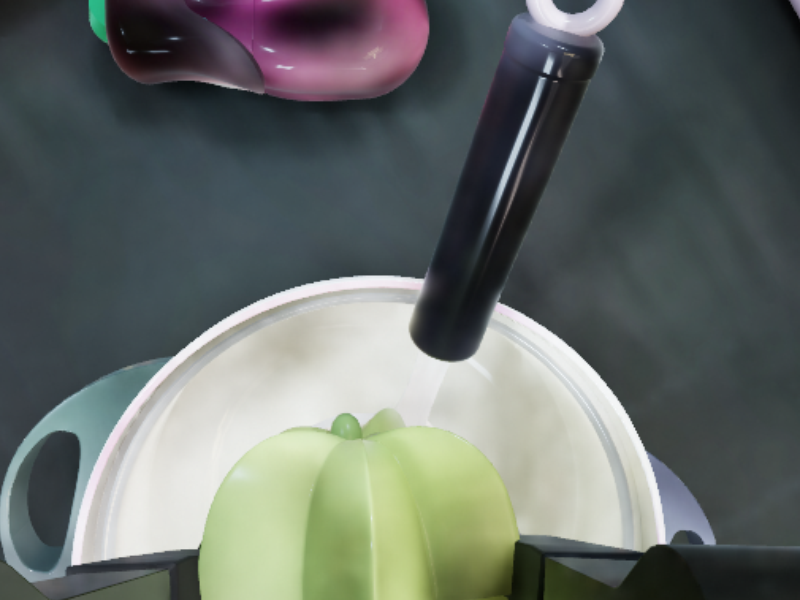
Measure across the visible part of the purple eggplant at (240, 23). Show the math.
Physical span ≈ 7.6 cm
Opposite edges: (90, 23), (428, 23)
Span in the image = 428 - 90 = 338 px
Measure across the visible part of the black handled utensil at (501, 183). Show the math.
Physical span ≈ 1.3 cm
Opposite edges: (462, 168), (541, 199)
Span in the image = sqrt((541 - 462)^2 + (199 - 168)^2) = 85 px
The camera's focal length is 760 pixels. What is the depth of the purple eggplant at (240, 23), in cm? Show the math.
Depth = focal length * physical span / span in the image = 760 * 7.6 / 338 = 17.1 cm
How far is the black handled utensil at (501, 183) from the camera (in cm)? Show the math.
Depth = focal length * physical span / span in the image = 760 * 1.3 / 85 = 11.6 cm
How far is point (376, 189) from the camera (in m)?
0.199
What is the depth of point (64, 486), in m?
0.196
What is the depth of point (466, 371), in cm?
20.1
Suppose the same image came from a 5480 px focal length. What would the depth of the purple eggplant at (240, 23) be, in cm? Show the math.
Depth = focal length * physical span / span in the image = 5480 * 7.6 / 338 = 123.2 cm
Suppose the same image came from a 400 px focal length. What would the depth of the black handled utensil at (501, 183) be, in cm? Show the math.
Depth = focal length * physical span / span in the image = 400 * 1.3 / 85 = 6.1 cm
